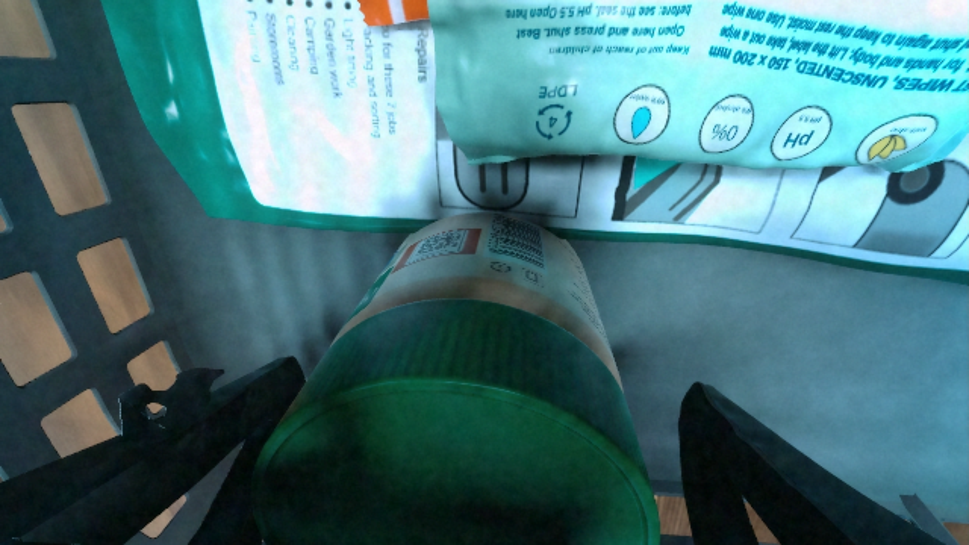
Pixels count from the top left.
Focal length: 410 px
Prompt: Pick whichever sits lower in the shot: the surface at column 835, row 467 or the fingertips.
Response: the surface at column 835, row 467

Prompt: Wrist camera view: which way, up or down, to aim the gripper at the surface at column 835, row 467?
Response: down

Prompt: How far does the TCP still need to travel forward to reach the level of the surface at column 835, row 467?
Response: about 0.03 m

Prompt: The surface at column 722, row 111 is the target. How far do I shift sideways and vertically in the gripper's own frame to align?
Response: 0.05 m to the right; 0.06 m up

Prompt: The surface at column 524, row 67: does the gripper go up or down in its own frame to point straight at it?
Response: up

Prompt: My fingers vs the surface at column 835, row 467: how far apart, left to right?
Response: 0.13 m to the right

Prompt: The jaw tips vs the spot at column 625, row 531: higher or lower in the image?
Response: higher

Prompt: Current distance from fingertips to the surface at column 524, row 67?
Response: about 0.07 m

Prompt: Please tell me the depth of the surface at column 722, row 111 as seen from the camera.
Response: about 0.08 m

